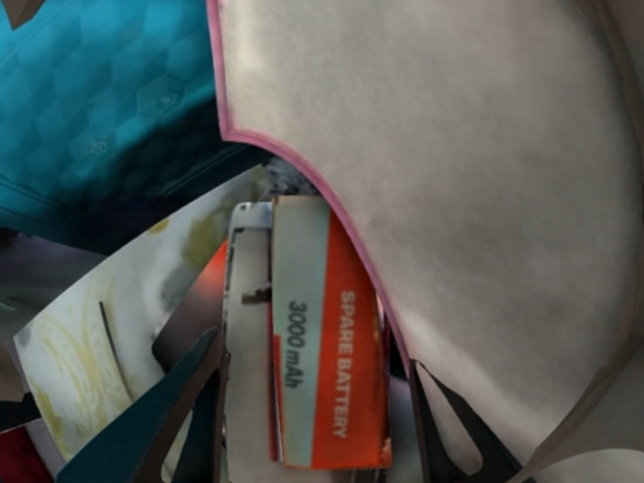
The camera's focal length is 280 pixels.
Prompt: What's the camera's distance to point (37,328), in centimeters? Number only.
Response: 11.6

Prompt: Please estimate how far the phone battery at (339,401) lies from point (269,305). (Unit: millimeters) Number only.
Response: 51

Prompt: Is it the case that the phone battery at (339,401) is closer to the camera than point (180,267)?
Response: Yes

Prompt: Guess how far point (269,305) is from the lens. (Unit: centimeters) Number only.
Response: 11.7

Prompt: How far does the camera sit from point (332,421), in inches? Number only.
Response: 4.1

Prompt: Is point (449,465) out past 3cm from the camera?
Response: Yes

